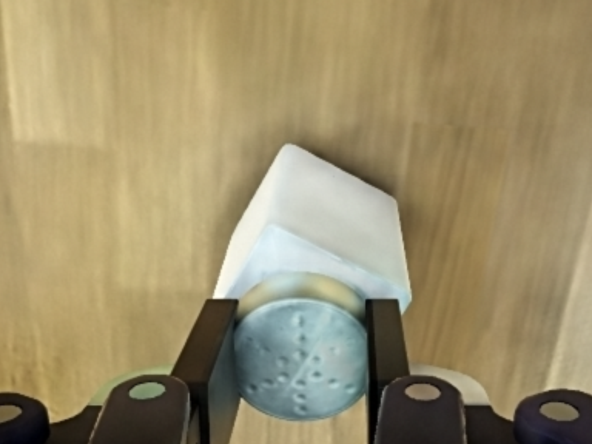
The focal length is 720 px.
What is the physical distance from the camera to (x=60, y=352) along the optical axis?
9.08 inches

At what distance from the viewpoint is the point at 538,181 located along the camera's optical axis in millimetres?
197

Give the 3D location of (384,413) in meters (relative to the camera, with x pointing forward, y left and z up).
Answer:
(0.099, -0.012, -0.026)

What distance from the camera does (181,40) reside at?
0.187 m

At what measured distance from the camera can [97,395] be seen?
119 millimetres

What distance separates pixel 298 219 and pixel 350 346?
0.030 meters

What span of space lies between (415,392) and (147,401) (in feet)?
0.126

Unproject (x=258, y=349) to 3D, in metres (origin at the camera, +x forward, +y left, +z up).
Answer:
(0.141, 0.007, -0.025)

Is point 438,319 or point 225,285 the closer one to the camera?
point 225,285

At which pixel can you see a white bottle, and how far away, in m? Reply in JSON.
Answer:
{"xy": [318, 216], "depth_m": 0.161}

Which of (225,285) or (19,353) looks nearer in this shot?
(225,285)

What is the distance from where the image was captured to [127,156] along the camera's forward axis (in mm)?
201

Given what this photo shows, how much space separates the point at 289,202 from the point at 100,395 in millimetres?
60

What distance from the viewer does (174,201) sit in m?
0.206

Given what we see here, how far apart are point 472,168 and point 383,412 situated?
0.112 m

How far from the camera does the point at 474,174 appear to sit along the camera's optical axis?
197mm

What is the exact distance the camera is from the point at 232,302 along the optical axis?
0.479 ft

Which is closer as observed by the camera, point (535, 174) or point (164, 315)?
point (535, 174)
